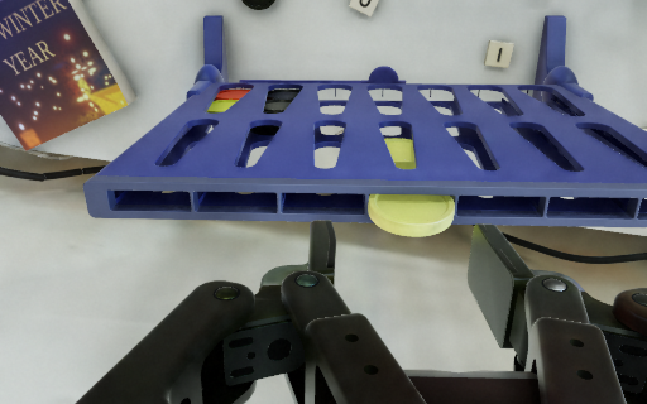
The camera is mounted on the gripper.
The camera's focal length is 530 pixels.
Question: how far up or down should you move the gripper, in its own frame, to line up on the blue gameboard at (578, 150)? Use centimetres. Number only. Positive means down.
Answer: -1.1

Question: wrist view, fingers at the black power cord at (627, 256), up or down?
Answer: down

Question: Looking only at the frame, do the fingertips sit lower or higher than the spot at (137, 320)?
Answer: higher

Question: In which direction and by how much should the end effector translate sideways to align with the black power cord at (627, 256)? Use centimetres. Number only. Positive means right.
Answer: 24.7

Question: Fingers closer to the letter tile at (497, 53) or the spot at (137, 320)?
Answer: spot at (137, 320)

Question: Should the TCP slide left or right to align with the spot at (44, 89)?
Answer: left

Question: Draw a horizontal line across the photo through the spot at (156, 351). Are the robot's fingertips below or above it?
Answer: above

